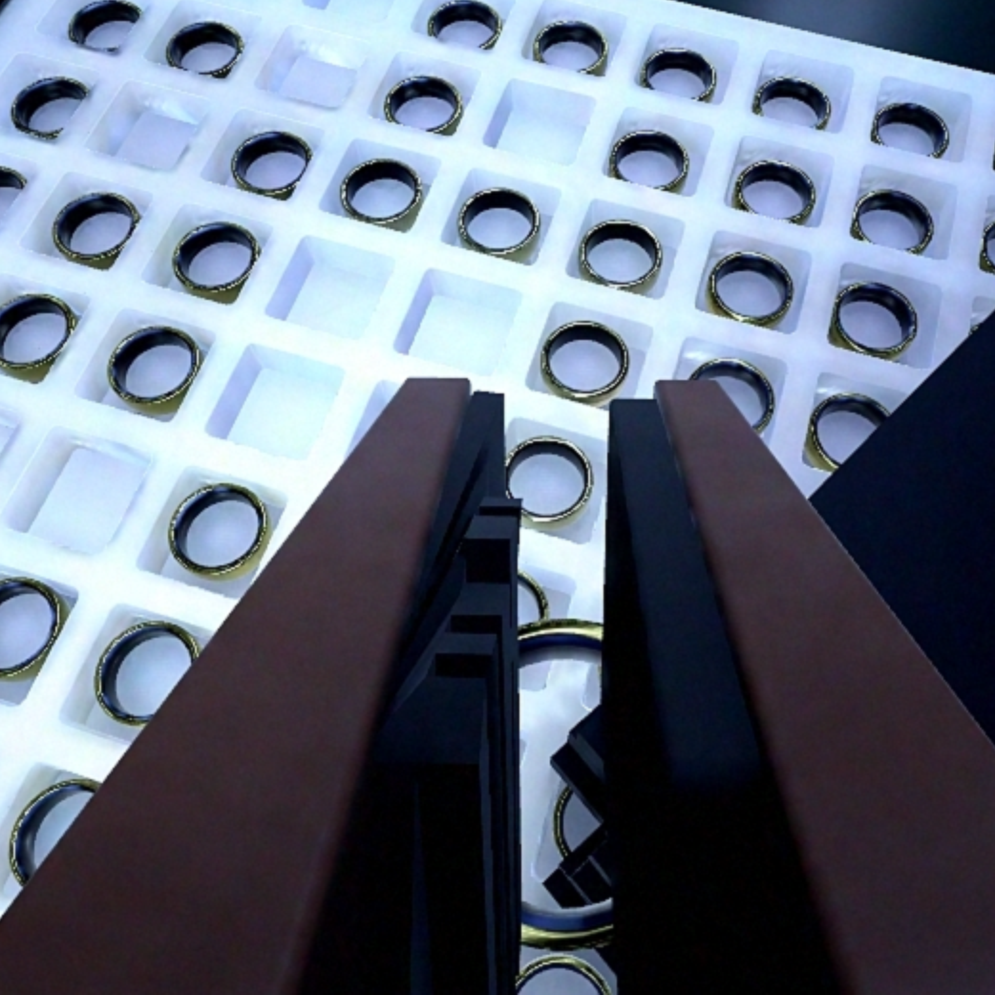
The left-right offset of the ring at (524, 207) with respect to the end effector is 10 millimeters left.
Projected onto the approach axis, the distance from the fingertips to the ring at (524, 207) comes to 217 millimeters.
